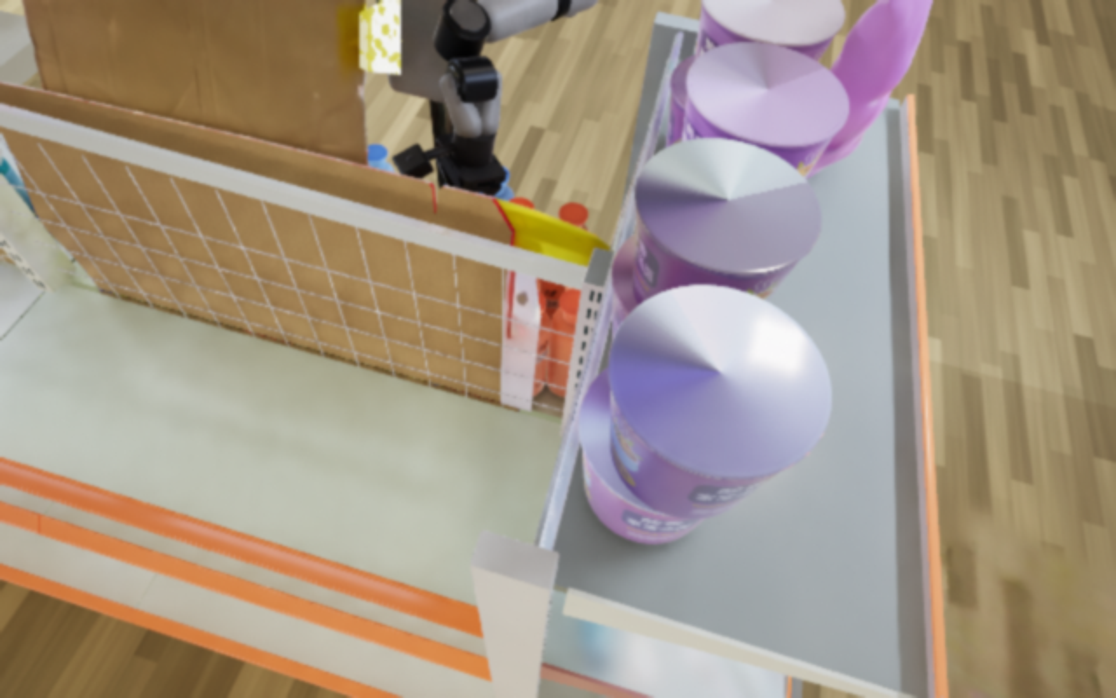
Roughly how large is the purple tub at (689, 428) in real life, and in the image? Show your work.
Physical size: about 14.9 cm
Edges: (717, 286), (723, 512)
Size in pixels = sqrt((723 - 717)^2 + (512 - 286)^2) = 226 px
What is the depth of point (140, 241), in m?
1.015
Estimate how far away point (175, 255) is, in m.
1.019
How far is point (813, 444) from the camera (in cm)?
40.1
